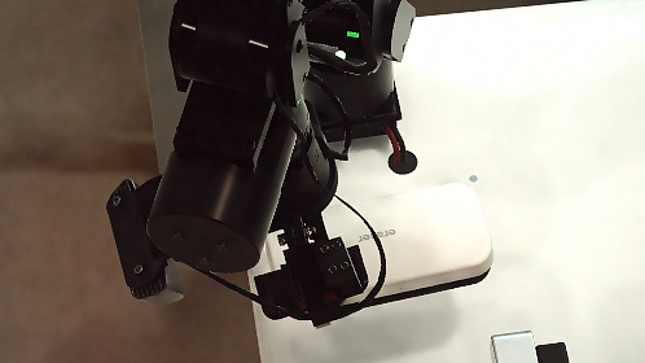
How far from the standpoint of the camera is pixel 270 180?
4.431 feet

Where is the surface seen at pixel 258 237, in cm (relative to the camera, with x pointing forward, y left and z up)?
(134.0, 3.3, -2.9)

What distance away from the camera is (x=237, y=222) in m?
1.329

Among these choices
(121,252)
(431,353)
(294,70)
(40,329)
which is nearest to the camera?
(294,70)

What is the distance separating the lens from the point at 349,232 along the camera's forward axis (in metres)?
1.540

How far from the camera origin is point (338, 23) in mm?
1532

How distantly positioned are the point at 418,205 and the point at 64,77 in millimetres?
1087

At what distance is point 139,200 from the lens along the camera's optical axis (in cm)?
147.3

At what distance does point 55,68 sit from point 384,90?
101.0 cm

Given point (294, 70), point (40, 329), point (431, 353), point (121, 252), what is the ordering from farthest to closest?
point (40, 329)
point (431, 353)
point (121, 252)
point (294, 70)

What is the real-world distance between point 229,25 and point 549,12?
18.09 inches

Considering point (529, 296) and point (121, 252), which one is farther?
point (529, 296)

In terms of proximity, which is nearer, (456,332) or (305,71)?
(305,71)

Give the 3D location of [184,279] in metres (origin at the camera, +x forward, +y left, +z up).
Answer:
(2.453, 0.130, -0.092)

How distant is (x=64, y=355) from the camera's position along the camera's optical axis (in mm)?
2411

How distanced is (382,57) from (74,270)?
3.073 ft

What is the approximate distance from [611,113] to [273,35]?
42.0cm

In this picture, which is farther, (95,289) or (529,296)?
(95,289)

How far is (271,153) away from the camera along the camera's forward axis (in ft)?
4.438

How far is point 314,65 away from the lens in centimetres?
159.8

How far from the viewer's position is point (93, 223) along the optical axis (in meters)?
2.489

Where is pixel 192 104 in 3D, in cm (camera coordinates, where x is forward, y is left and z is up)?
(134.6, 6.7, 4.0)

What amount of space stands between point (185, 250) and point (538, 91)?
0.391 meters
